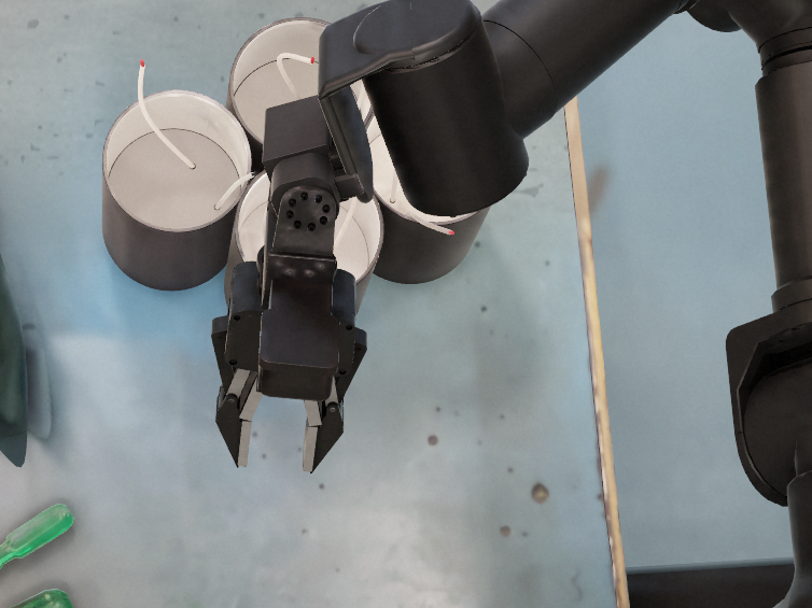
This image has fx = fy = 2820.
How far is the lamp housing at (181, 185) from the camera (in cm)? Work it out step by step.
Actual size ≈ 10.0 cm
Opposite edges: (102, 159), (237, 204)
Size in pixels = √((237 − 102)² + (204 − 159)²) = 142 px
Depth = focal length × actual size ÷ size in pixels = 2820 × 10.0 ÷ 142 = 198.6 cm
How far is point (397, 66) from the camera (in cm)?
162.2
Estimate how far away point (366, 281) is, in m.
1.99
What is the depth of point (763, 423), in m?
1.75
